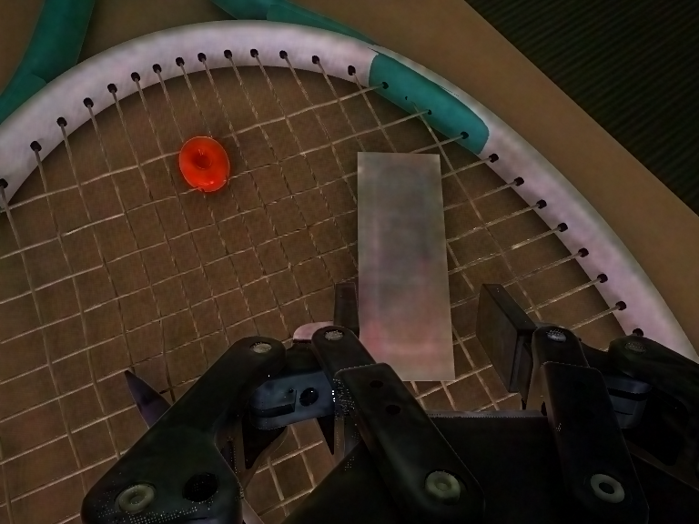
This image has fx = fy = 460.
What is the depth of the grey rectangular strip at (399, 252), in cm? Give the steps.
Real size: about 9.4 cm
Edges: (393, 152), (408, 381)
Size in pixels = sqrt((408 - 393)^2 + (381 - 152)^2) = 229 px
Distance = focal length * real size / size in pixels = 460 * 9.4 / 229 = 18.9 cm
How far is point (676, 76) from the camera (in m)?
1.237
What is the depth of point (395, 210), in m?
0.187
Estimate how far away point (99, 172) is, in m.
0.204
